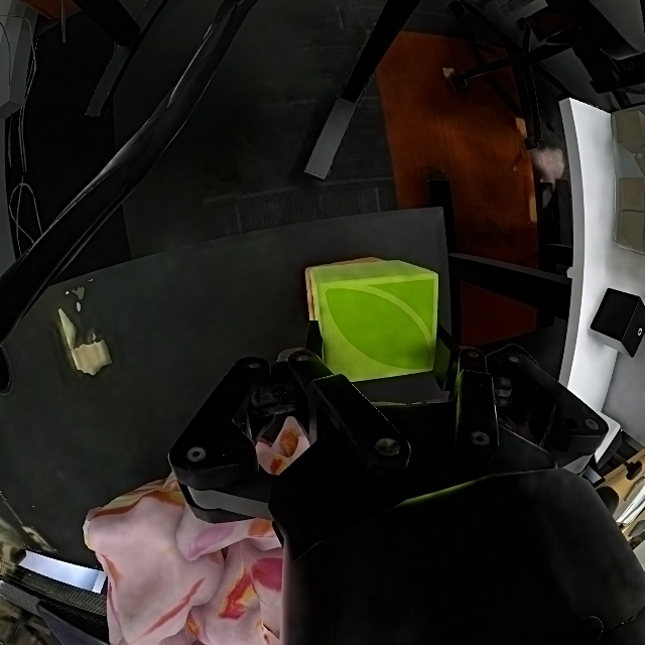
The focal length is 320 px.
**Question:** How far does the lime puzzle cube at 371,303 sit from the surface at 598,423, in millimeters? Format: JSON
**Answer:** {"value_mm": 104}

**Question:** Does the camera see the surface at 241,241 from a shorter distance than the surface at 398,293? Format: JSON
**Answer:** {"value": false}

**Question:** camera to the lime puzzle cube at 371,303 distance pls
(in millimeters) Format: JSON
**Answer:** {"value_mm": 136}

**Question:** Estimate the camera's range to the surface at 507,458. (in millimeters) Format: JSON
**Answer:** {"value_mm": 72}

